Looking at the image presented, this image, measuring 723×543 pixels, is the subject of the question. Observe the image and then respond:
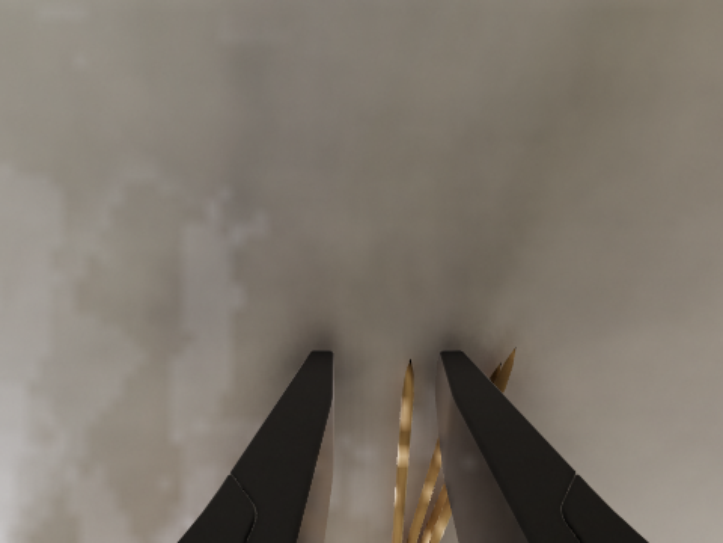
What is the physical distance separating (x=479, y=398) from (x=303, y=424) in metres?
0.027

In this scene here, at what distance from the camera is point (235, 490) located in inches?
3.14

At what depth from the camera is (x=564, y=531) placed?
7.5 centimetres

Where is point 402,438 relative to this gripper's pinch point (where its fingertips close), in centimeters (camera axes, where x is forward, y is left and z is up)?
(0.7, -0.4, -1.4)

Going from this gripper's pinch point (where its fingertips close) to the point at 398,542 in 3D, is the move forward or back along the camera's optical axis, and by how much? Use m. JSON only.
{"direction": "forward", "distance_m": 0.024}

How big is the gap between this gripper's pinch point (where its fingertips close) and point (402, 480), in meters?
0.027

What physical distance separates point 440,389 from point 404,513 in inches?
1.61

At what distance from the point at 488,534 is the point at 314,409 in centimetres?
3.0

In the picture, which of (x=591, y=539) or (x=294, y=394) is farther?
(x=294, y=394)

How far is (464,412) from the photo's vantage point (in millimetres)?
96

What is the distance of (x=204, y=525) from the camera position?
74 mm

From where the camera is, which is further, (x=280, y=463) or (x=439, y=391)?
(x=439, y=391)

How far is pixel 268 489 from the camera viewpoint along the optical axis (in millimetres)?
80

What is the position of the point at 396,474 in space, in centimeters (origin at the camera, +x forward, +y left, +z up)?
(13.1, -0.7, -4.1)

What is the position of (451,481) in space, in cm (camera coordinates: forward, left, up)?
(10.5, -1.4, -3.4)

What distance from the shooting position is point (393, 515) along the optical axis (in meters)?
0.139

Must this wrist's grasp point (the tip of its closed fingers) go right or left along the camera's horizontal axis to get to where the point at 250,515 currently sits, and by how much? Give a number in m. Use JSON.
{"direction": "left", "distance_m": 0.017}

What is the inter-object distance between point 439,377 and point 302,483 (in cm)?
4.0

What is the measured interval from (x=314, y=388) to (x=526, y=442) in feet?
0.107

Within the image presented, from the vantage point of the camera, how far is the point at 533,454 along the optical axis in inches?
3.45

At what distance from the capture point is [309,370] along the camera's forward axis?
0.349 feet

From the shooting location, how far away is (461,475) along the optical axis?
9.9 cm

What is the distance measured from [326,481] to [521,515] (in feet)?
0.108

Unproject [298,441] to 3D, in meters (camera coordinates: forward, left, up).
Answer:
(0.089, 0.009, -0.023)
